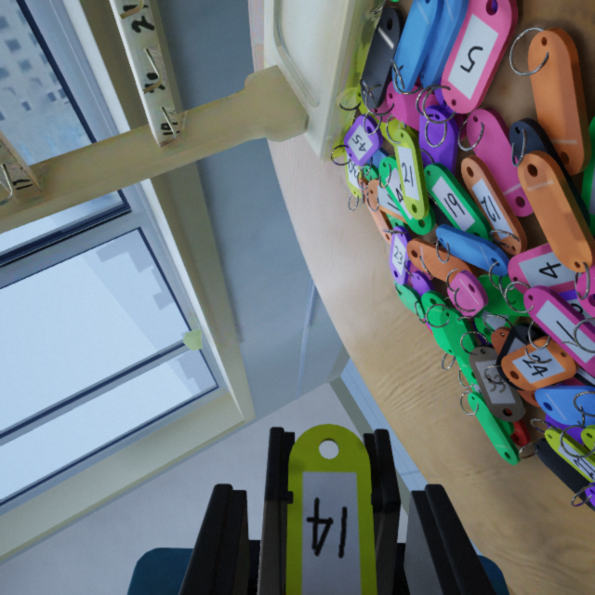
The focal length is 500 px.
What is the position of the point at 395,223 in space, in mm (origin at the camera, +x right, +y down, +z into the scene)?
(63, -47, 316)

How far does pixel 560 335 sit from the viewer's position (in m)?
0.213

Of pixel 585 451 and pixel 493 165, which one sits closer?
pixel 493 165

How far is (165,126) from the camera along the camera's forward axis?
0.947 feet

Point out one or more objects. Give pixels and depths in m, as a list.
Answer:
- wooden hook rack (317, 75): 0.294 m
- yellow key tag (339, 557): 0.118 m

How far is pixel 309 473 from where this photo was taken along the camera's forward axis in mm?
127

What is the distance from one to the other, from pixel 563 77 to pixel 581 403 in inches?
5.44

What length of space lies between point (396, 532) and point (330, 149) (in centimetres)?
24.8

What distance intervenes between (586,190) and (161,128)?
0.728 ft

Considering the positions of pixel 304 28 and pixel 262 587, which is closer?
pixel 262 587

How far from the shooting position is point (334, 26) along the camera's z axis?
244 millimetres

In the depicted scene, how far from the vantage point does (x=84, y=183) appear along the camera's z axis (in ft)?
0.956

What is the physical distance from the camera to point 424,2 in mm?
201

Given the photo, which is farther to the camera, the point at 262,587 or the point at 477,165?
the point at 477,165

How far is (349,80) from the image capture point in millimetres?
266

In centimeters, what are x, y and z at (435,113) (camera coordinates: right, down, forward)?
(6.1, -8.1, 21.9)

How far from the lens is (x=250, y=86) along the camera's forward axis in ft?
1.063

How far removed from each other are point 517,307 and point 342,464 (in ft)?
0.490
